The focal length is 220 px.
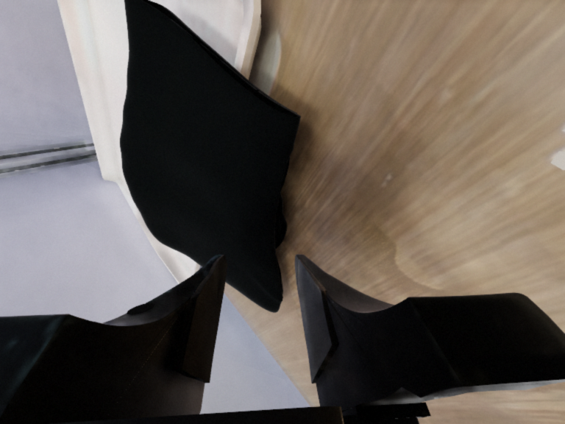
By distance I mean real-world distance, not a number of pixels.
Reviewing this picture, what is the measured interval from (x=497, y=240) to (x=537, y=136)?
0.045 m

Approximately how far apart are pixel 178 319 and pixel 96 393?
36mm

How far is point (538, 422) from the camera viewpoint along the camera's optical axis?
0.119 metres

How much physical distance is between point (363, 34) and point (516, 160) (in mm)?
84

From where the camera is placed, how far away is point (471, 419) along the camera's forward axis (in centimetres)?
14.5

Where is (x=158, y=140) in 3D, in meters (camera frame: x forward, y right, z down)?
(0.167, -0.093, -0.054)

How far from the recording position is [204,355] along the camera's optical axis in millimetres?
96

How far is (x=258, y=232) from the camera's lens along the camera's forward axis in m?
0.158

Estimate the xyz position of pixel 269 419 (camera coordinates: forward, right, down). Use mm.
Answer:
(26, -1, 24)

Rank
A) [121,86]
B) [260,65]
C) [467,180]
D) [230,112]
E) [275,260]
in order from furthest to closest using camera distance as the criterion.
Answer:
1. [121,86]
2. [275,260]
3. [260,65]
4. [230,112]
5. [467,180]

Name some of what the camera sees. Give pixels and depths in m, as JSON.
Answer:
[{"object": "black folded cloth", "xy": [197, 112], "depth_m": 0.137}]

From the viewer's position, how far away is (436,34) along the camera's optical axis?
8.8 cm

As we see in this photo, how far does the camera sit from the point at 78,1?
24.9 cm

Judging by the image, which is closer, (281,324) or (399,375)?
(399,375)

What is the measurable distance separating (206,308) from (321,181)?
0.327 feet

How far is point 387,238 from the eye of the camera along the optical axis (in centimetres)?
13.4

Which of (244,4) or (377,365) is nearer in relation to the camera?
(377,365)

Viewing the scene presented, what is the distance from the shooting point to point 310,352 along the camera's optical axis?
0.109 meters
